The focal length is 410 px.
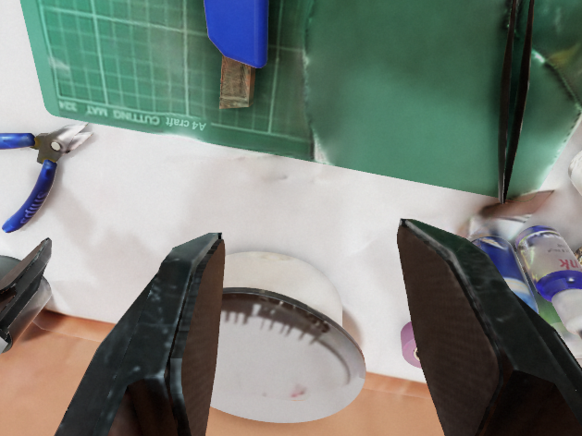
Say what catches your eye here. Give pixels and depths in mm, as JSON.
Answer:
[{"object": "blue utility knife", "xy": [240, 19], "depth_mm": 189}, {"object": "blue side cutters", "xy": [51, 150], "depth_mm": 266}, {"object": "black tweezers", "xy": [502, 118], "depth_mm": 210}]

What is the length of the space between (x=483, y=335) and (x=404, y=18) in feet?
0.588

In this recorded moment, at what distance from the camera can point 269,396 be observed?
0.326 meters

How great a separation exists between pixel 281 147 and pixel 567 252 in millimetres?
176

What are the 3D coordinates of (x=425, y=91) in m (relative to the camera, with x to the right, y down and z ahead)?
(0.071, -0.067, 0.216)

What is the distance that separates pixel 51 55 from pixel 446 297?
252 millimetres

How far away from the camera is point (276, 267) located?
288 mm

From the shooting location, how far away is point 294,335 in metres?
0.279

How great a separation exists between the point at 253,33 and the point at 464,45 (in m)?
0.103

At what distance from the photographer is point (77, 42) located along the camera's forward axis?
22.4 centimetres

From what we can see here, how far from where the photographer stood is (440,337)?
0.248 ft

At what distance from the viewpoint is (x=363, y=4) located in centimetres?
19.5

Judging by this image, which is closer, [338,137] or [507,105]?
[507,105]

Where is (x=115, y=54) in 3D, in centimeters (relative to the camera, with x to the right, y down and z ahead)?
(-9.9, -9.2, 22.6)

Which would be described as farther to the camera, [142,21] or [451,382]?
[142,21]

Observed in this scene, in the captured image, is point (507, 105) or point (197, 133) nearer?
point (507, 105)

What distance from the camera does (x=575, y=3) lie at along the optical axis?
0.604ft

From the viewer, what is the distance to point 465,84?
0.211 m
